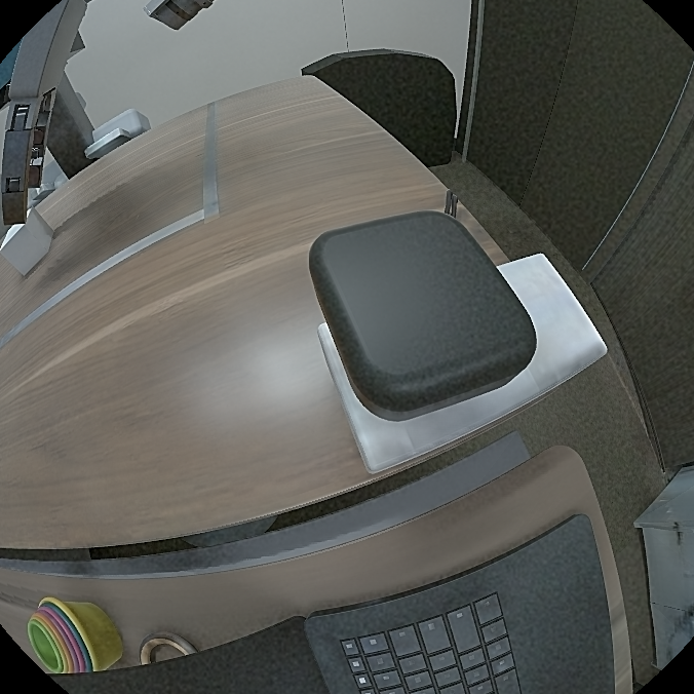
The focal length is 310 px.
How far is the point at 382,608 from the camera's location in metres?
0.149

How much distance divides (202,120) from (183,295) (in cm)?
43.5

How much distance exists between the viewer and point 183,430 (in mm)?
173

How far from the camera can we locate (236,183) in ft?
0.937

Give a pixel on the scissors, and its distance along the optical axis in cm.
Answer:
(162,639), 13.5 cm

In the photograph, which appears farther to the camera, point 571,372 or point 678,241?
point 678,241

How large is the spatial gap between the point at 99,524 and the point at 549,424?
1235 mm

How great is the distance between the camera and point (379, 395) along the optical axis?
0.242ft

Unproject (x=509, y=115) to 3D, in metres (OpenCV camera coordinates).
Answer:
(0.839, -1.199, 1.132)

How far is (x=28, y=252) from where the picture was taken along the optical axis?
10.78 inches

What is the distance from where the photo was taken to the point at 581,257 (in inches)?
45.54

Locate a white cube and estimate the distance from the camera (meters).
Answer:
(24, 249), 0.266 meters

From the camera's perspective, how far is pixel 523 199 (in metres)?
1.387

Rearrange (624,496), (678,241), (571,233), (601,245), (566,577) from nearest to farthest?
(566,577)
(678,241)
(624,496)
(601,245)
(571,233)

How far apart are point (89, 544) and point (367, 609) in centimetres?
20.1

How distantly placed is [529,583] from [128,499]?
0.277 m

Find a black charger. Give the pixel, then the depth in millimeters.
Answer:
[401, 341], 76 millimeters

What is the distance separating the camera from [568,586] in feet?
0.443

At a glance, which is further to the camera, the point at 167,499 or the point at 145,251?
the point at 145,251

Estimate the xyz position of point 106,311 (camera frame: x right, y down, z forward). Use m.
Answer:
(-0.223, -0.032, 0.226)
